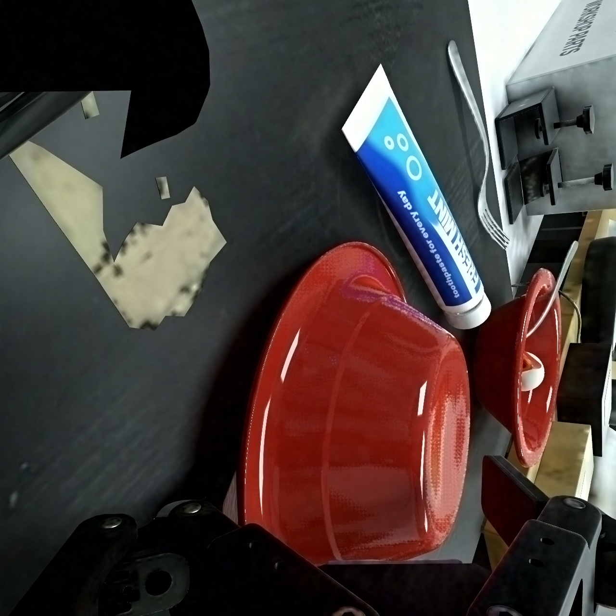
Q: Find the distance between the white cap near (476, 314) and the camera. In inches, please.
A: It's roughly 12 inches from the lens.
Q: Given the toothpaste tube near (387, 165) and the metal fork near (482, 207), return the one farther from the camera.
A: The metal fork is more distant.
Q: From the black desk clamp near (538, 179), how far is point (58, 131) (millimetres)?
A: I get 846 millimetres.
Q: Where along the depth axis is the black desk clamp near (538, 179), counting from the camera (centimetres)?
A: That's 79 centimetres.
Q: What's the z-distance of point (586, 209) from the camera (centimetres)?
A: 81 centimetres.
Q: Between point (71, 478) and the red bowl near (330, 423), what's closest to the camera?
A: It looks like point (71, 478) is nearer.
